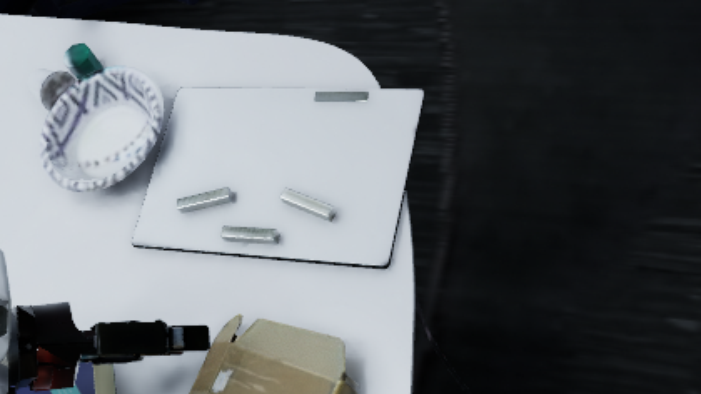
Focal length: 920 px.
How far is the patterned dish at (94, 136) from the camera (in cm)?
102.9
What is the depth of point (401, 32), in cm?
193.8
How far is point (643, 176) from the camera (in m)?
1.645
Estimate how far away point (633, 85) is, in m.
1.717
